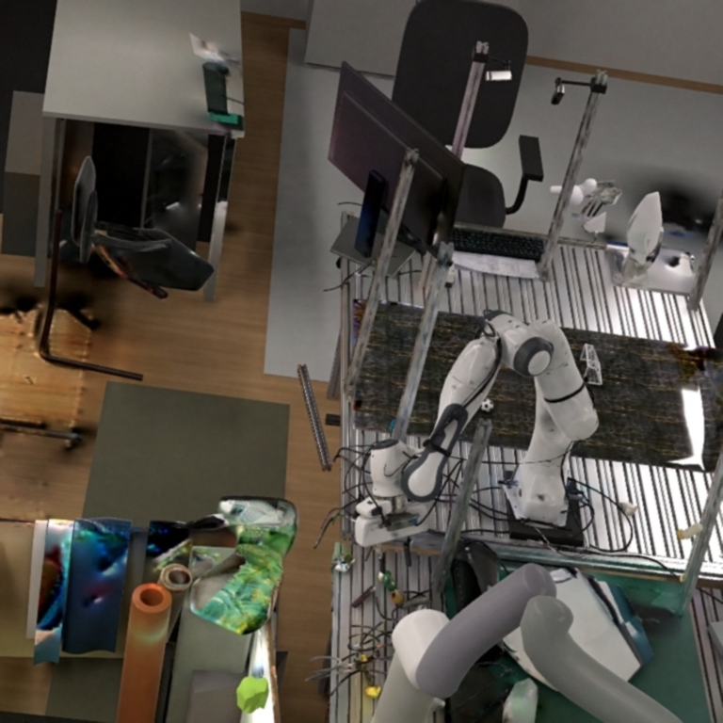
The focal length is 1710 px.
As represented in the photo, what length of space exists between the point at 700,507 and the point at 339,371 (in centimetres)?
160.5

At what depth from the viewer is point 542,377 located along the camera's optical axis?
14.394 ft

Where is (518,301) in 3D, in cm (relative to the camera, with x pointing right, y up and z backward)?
(49.7, 19.0, -543.6)

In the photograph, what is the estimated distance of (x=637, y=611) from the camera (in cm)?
452.6

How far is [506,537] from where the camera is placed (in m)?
4.601

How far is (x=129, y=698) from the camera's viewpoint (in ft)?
15.145

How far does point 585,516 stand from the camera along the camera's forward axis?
4.721 metres

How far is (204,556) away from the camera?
15.227 feet

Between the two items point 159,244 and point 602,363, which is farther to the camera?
point 159,244

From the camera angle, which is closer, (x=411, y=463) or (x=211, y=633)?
(x=411, y=463)

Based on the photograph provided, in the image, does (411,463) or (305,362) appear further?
(305,362)

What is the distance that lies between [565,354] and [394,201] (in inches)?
24.24

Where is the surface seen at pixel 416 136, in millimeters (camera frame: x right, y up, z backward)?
(165, 674, -5143)

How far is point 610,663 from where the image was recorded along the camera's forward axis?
4340mm

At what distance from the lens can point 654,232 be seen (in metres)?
5.467

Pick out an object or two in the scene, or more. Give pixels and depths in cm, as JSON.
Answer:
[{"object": "multicoloured cloth", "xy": [47, 631], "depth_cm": 472.9}, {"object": "keyboard", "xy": [464, 239], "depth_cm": 561.0}, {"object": "orange roll", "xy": [147, 614], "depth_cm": 439.6}, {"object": "green cloth", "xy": [257, 579], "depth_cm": 454.4}]

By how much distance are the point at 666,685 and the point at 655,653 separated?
0.344 feet

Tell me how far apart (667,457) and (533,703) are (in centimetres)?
107.5
